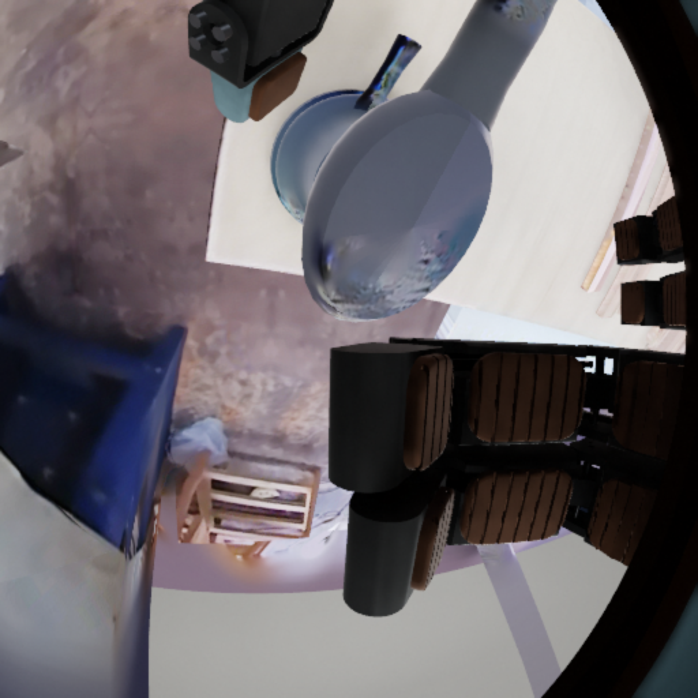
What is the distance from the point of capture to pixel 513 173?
25.6 cm

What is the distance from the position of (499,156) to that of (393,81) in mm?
121

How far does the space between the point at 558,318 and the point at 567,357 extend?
37.2 cm

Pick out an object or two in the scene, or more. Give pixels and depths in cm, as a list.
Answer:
- power sander (352, 161): 11.2 cm
- pale wooden strip (649, 156): 23.3 cm

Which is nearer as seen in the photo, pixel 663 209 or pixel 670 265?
pixel 663 209

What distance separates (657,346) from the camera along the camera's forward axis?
0.425m

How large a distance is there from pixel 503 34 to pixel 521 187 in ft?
0.665

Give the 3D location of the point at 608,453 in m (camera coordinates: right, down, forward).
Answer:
(0.062, 0.025, 0.066)

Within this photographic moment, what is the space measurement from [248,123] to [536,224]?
266mm

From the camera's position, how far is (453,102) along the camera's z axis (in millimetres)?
105

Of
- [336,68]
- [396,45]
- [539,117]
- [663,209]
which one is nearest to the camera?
[663,209]

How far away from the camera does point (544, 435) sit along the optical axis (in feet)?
0.206

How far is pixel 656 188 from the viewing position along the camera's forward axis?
270 mm

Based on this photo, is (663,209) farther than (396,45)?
No

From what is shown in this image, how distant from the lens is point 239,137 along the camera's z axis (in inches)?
8.38

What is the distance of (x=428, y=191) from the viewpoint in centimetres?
11.7

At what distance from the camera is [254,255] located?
274 millimetres

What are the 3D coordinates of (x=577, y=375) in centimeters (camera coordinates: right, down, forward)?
(4.6, 0.5, 6.1)
